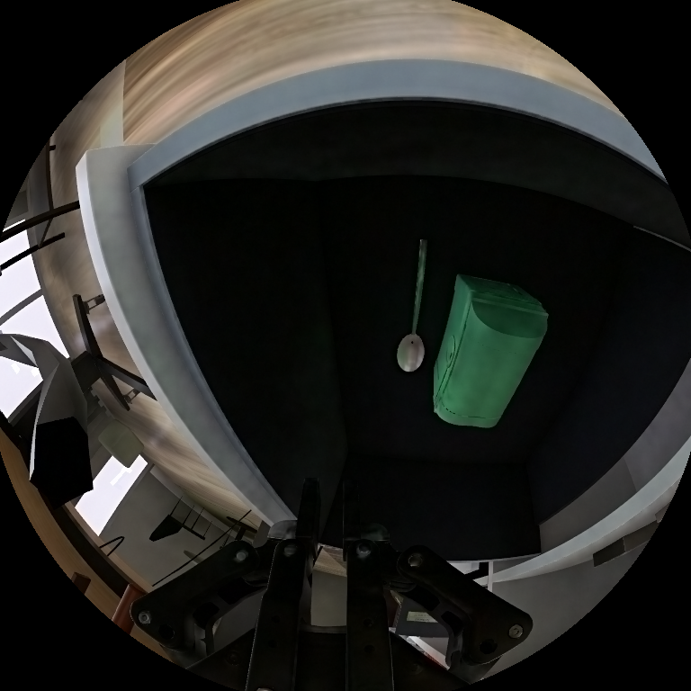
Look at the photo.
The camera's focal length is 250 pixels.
Check: the teaspoon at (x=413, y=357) lies to the left of the end effector? (yes/no)
no
How far to the left or right of where the gripper is pointing is the green case at (x=489, y=337)? A rough figure will do.
11 cm to the right
In the approach direction, what's the distance between the fingertips and the teaspoon? A rough figure will do.
20 cm
Could you estimate how far the spot at (x=247, y=488) is from the fingertips of the gripper? A rough figure will do.
9 cm
Lateral shift needed to align the end effector with the spot at (x=179, y=270)? A rough figure will do.
7 cm to the left
Depth estimate for the green case at (x=489, y=337), please. A rough figure will do.
16 cm
